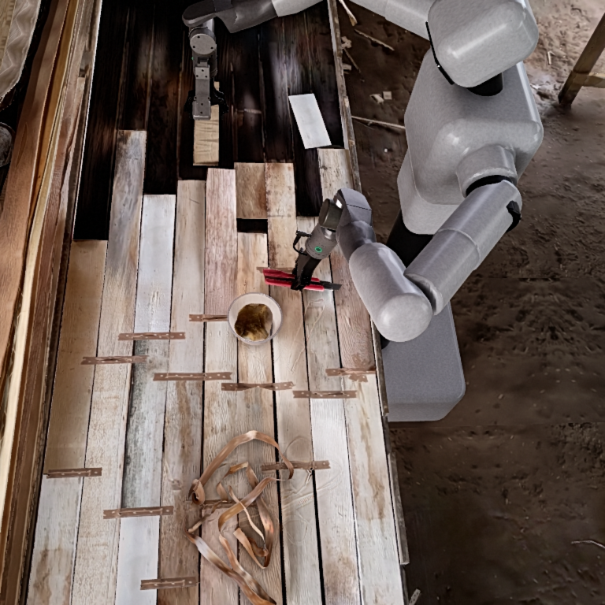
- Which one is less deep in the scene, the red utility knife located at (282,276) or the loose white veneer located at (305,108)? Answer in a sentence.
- The red utility knife is in front.
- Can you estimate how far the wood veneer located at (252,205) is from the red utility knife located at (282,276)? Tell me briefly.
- Roughly 0.8 feet in a straight line.
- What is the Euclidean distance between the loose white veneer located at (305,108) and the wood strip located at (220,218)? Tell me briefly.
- Around 1.5 feet, point to point.
